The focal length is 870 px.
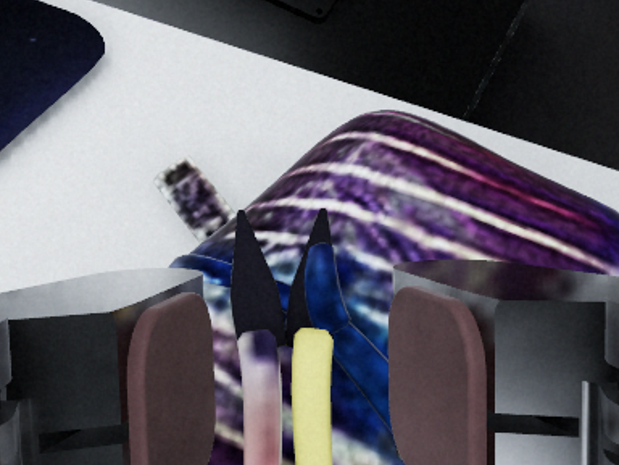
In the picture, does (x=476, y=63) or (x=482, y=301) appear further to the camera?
(x=476, y=63)

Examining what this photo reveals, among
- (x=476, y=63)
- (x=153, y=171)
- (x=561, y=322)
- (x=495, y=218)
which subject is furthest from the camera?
(x=476, y=63)

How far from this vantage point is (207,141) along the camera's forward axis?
0.32 meters

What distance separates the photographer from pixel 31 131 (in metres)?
0.32

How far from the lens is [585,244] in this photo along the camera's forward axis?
0.749 feet

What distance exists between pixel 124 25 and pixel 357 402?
0.19m

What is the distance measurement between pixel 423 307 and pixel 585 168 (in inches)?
7.99

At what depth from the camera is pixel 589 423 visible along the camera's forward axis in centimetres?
11.2

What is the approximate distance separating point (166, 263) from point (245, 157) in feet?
0.16

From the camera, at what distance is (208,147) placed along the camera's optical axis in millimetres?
314

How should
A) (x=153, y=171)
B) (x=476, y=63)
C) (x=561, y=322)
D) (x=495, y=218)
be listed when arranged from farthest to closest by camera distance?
(x=476, y=63) → (x=153, y=171) → (x=495, y=218) → (x=561, y=322)

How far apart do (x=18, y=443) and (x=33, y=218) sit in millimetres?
210

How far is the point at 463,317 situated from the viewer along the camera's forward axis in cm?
11.9

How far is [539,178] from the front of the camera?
0.24 m

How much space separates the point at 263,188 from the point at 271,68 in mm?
48

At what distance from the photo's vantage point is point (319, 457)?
0.649 ft

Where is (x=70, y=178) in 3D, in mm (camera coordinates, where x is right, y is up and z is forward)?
(-86, 19, 309)

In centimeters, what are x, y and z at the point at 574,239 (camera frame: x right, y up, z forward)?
(6.9, -0.2, 22.8)

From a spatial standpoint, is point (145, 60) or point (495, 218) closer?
point (495, 218)

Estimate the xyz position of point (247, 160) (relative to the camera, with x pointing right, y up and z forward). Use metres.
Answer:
(-0.022, 0.026, 0.312)

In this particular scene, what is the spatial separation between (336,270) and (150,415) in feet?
0.34

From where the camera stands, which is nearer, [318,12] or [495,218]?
[495,218]

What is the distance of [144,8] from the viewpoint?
2.982ft
